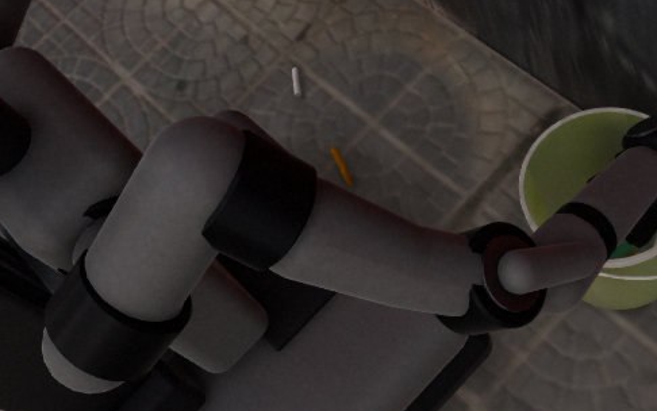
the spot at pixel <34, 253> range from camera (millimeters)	729
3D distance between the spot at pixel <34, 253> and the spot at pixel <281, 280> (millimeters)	418
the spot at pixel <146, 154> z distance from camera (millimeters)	653
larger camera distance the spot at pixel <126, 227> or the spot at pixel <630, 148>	spot at pixel <630, 148>
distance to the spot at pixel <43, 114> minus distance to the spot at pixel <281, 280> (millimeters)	-354
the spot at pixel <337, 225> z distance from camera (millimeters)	671
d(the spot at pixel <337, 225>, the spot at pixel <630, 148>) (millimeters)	387
